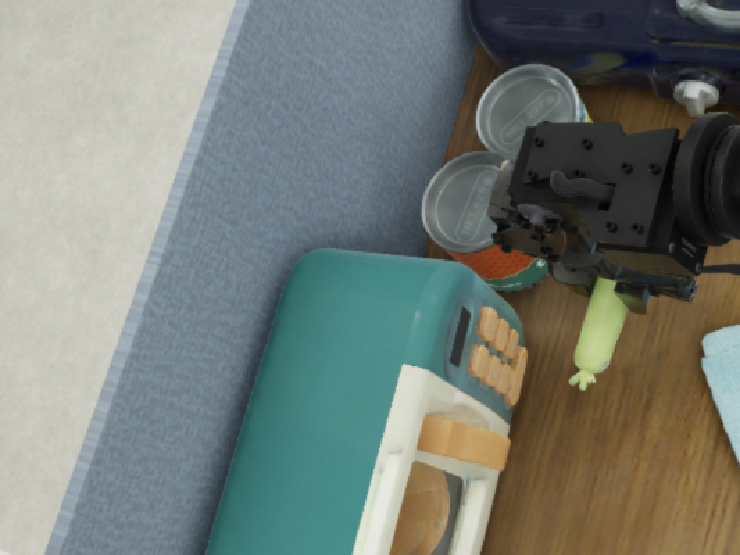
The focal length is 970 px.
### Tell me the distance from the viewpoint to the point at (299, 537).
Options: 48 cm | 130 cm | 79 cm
48 cm

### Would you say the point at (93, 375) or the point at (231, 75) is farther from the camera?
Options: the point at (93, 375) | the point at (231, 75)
the point at (93, 375)

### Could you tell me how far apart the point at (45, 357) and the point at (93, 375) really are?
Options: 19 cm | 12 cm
12 cm

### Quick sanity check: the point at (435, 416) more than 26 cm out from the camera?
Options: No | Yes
Yes

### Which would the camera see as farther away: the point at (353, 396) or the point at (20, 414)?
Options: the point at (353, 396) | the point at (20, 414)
the point at (20, 414)

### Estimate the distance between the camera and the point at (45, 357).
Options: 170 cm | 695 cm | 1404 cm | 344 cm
170 cm

